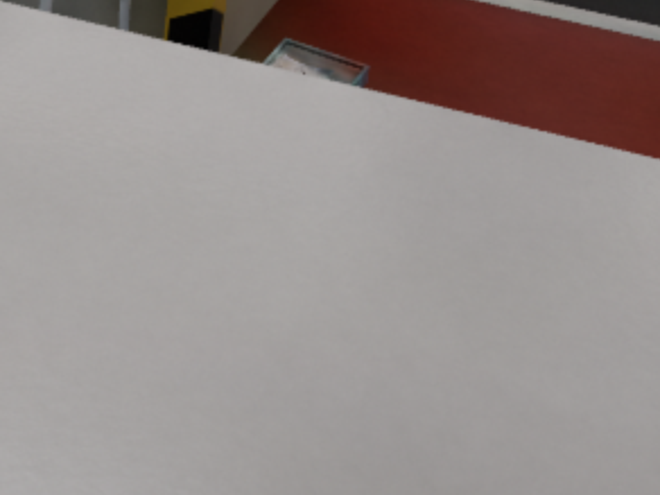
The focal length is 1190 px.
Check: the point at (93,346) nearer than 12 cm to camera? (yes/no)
no
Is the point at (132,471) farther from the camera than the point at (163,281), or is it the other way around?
point at (163,281)
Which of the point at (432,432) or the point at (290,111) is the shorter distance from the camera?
point at (432,432)
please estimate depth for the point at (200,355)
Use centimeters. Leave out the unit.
24.3
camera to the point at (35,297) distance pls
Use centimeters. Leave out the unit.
25.0
